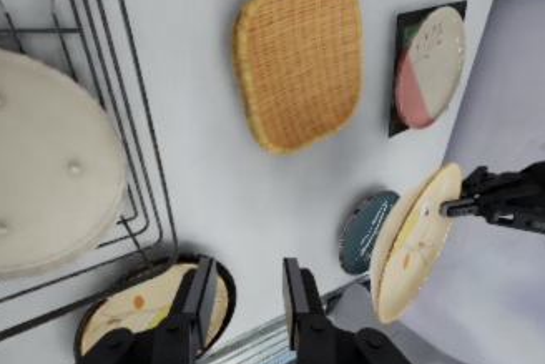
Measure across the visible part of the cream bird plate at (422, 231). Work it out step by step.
Real size ≈ 16.7 cm
Edges: (375, 310), (448, 163)
Apparent size = sqrt((448 - 375)^2 + (310 - 163)^2) = 164 px
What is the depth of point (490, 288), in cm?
73.3
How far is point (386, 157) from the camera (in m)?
0.605
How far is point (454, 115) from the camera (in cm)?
70.3
